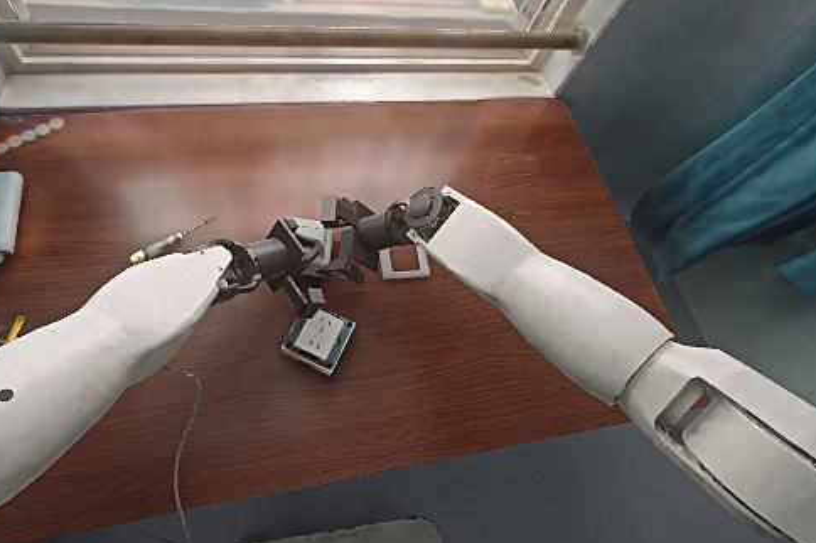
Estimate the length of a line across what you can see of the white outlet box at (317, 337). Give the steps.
Actual size ≈ 8.6 cm
Edge pixels: (305, 362), (330, 312)
Size in pixels = √((330 − 305)² + (362 − 312)²) = 56 px
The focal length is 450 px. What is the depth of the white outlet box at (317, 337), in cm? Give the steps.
Distance from the camera = focal length × actual size / size in pixels = 450 × 8.6 / 56 = 69.1 cm
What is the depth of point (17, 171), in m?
0.790
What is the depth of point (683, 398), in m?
0.412
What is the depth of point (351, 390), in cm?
70.5
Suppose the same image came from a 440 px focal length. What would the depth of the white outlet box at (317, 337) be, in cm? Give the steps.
Distance from the camera = focal length × actual size / size in pixels = 440 × 8.6 / 56 = 67.6 cm
